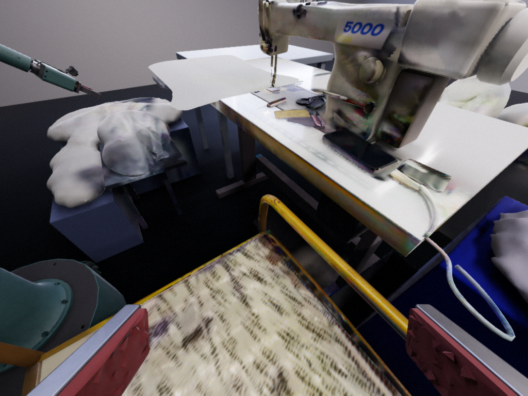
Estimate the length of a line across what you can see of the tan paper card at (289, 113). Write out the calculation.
Real size: about 9.3 cm
Edge pixels: (274, 114), (309, 113)
Apparent size = sqrt((309 - 274)^2 + (114 - 113)^2) = 35 px
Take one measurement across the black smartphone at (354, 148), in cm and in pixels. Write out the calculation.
Real size: about 14.0 cm
Edge pixels: (327, 133), (388, 168)
Apparent size = sqrt((388 - 327)^2 + (168 - 133)^2) = 70 px
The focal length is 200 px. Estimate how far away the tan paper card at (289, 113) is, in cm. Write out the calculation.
Distance = focal length * real size / apparent size = 200 * 9.3 / 35 = 53.1 cm
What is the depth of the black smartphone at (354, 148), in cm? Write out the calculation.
Distance = focal length * real size / apparent size = 200 * 14.0 / 70 = 40.0 cm
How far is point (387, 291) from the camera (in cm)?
82.3
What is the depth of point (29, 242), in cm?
110.7
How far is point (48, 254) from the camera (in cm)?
105.6
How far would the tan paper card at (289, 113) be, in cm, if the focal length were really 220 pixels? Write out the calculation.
Distance = focal length * real size / apparent size = 220 * 9.3 / 35 = 58.5 cm
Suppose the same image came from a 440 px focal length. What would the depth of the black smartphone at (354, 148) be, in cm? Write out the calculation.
Distance = focal length * real size / apparent size = 440 * 14.0 / 70 = 88.0 cm
